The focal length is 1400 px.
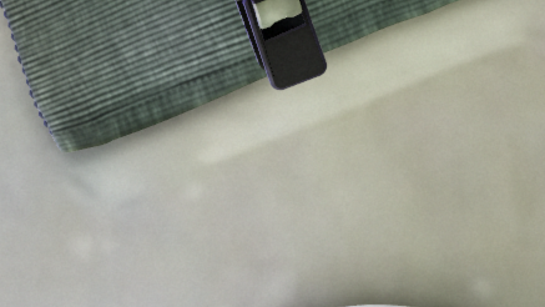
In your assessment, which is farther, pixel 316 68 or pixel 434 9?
pixel 434 9

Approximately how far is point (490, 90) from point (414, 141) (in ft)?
0.131

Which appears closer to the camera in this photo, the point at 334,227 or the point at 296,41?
the point at 296,41

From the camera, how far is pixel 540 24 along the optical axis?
2.012 ft

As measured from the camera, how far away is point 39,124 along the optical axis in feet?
2.035

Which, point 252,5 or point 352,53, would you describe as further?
point 352,53

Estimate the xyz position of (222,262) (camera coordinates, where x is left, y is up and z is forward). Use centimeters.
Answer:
(2.1, -4.6, 59.4)

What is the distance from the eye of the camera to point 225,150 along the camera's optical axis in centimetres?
60.9

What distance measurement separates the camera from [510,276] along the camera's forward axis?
581 mm

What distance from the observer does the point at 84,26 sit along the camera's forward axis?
62.8cm

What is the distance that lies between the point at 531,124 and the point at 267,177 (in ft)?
0.377

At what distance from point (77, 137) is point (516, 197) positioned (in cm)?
18.9

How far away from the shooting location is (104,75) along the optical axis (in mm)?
620

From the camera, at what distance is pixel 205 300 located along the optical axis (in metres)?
0.589

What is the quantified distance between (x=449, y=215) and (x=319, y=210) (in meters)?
0.055

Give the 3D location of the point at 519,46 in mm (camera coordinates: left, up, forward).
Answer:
(-107, 46, 611)

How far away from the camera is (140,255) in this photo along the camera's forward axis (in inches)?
23.54

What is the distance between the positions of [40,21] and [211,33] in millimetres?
78

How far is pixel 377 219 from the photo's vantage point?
23.36 inches

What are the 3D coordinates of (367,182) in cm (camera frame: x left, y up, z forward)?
(-4.0, -1.2, 59.9)

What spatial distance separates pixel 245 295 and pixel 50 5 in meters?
0.160
